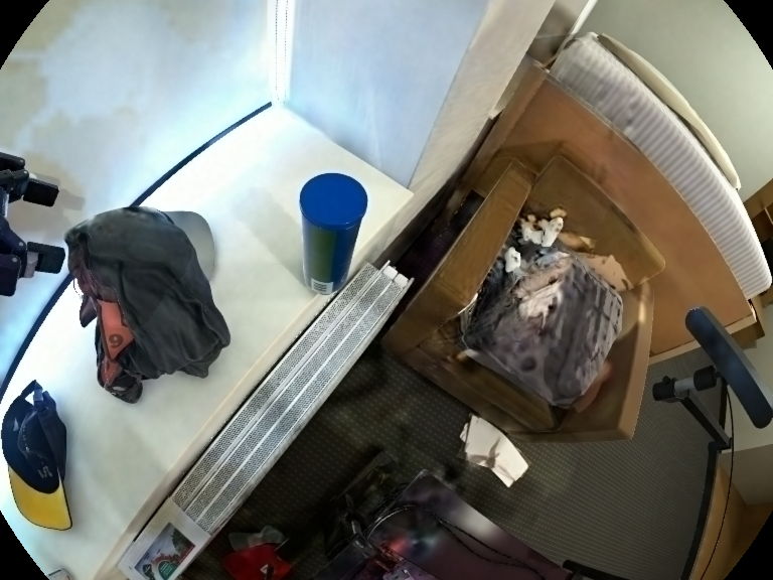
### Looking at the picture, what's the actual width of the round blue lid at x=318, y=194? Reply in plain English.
Approximately 0.077m.

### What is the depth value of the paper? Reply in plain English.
The depth is 1.215m.

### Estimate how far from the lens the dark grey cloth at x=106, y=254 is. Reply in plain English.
I'd estimate 0.194m.

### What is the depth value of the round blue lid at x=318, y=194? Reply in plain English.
0.328m or so.

